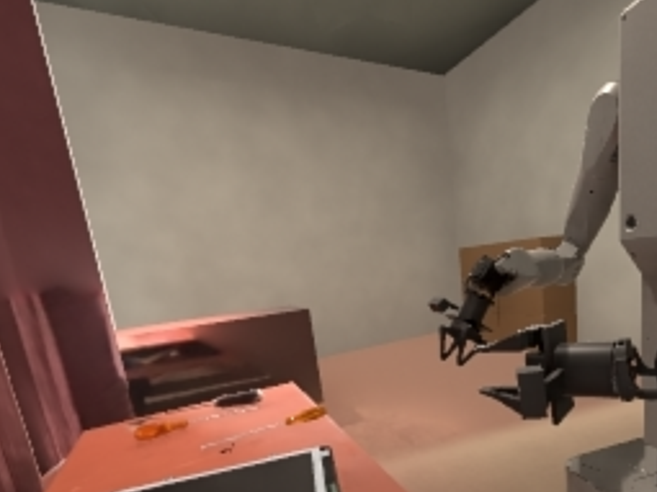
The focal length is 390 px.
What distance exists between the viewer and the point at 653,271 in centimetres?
67.1

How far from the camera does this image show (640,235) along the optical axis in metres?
0.66

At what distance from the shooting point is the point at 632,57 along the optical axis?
2.318 ft

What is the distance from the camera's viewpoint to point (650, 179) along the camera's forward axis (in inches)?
25.39

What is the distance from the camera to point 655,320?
0.66 metres

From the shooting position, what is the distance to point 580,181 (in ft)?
3.13

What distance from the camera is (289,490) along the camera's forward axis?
0.44 meters
